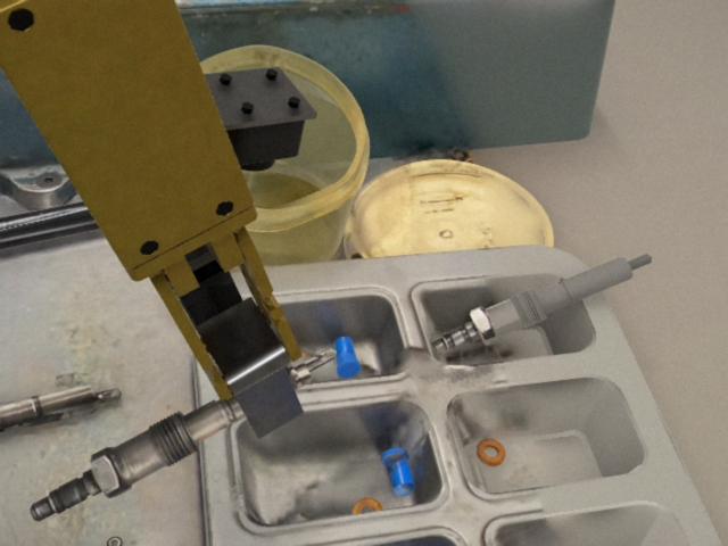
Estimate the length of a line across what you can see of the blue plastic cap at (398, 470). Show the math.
True size ~ 2.5 cm
Endpoints: (391, 448), (407, 495)
Size in pixels = sqrt((407 - 391)**2 + (495 - 448)**2) = 50 px
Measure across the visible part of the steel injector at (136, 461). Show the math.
True size ~ 1.7 cm
Endpoints: (125, 442), (145, 477)
Size in pixels = sqrt((145 - 125)**2 + (477 - 442)**2) = 40 px
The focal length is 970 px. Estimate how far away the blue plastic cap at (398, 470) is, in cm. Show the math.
Distance = focal length * true size / size in pixels = 970 * 2.5 / 50 = 48.5 cm
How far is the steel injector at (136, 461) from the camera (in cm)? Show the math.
Distance = focal length * true size / size in pixels = 970 * 1.7 / 40 = 41.2 cm
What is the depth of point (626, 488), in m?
0.478
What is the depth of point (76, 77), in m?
0.218
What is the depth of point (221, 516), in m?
0.443
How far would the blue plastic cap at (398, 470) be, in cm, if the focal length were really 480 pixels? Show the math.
Distance = focal length * true size / size in pixels = 480 * 2.5 / 50 = 24.0 cm
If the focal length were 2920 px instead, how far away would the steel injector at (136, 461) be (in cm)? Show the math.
Distance = focal length * true size / size in pixels = 2920 * 1.7 / 40 = 124.1 cm
